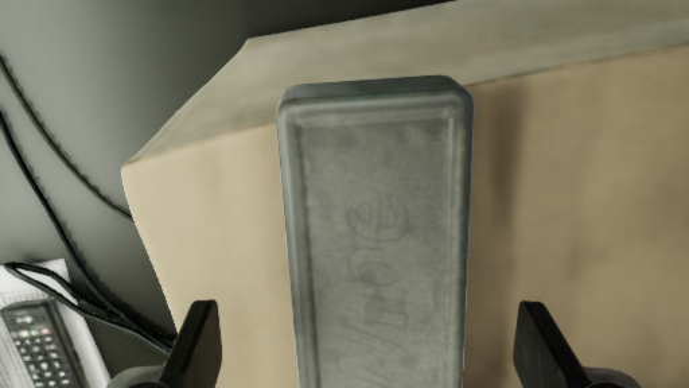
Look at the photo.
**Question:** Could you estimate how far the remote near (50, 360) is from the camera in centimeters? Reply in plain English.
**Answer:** From where the picture was taken, the remote near (50, 360) is about 51.2 cm away.

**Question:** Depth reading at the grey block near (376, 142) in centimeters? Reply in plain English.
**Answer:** The picture puts the grey block near (376, 142) at a depth of 15.0 cm.

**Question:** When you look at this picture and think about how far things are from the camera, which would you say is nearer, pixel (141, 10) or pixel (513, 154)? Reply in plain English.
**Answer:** Weighing pixel (141, 10) against pixel (513, 154) for camera distance, the nearer is pixel (513, 154).

